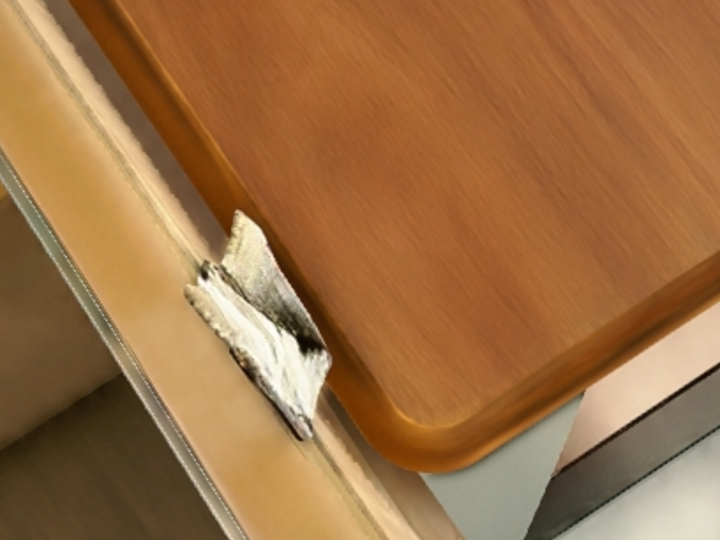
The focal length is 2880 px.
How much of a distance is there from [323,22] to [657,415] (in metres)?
0.717

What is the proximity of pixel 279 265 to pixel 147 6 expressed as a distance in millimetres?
76

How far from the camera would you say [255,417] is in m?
0.643

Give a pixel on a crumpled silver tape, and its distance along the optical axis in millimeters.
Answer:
(258, 336), 679 millimeters

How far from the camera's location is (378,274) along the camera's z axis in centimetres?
71.8

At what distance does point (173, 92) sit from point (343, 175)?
4.8 cm

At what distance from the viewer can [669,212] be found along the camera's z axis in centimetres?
72.3

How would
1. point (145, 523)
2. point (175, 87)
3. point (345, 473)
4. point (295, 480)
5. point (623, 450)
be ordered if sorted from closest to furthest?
point (295, 480), point (345, 473), point (175, 87), point (145, 523), point (623, 450)

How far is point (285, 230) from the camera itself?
0.721 meters

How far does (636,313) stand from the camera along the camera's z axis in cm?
71.8

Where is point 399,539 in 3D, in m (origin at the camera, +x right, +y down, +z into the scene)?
(0.010, 0.066, 0.703)

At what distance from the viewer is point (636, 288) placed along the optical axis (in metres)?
0.718

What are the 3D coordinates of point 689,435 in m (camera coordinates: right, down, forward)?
(0.162, 0.081, 1.419)

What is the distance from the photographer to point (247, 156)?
0.725 m

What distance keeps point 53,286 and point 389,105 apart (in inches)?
3.80

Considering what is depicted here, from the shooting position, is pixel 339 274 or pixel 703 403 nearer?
pixel 339 274

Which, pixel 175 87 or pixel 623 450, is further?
pixel 623 450

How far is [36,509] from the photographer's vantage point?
2.767ft
